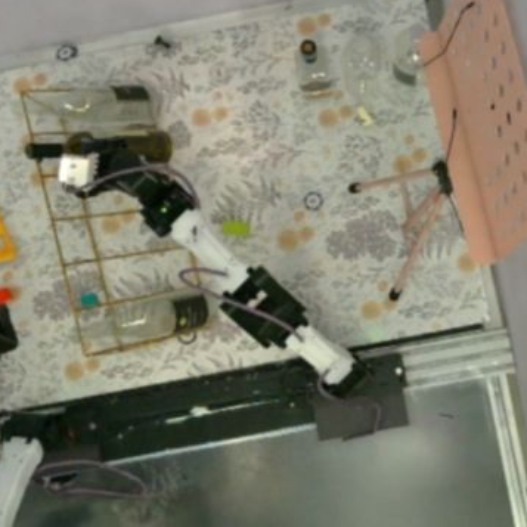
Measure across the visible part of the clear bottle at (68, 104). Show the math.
Real size ~ 29.9 cm
Edge pixels: (10, 104), (160, 104)
Size in pixels = 160 - 10 = 150 px
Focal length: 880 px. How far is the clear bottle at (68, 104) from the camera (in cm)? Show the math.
Depth = focal length * real size / size in pixels = 880 * 29.9 / 150 = 175.4 cm
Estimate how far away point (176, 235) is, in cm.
145.2
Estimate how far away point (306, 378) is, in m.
1.737
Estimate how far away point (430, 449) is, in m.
1.736
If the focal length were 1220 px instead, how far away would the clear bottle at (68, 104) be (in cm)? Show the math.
Depth = focal length * real size / size in pixels = 1220 * 29.9 / 150 = 243.2 cm
